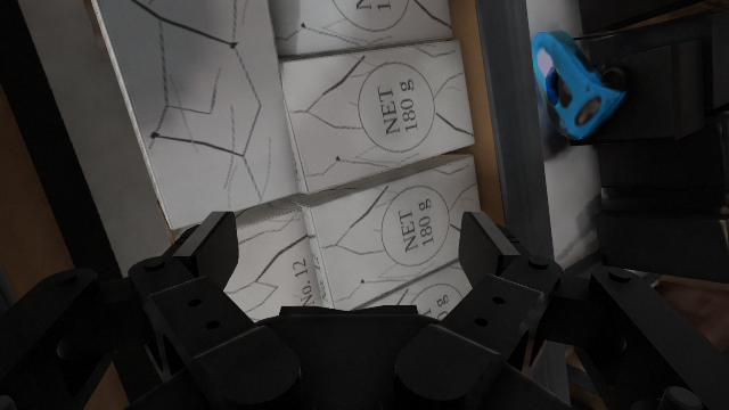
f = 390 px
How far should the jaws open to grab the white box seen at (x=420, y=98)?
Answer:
3.0 inches.
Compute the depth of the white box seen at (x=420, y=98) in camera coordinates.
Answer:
10.5 inches.
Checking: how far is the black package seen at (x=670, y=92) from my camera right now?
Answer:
30.5 inches.
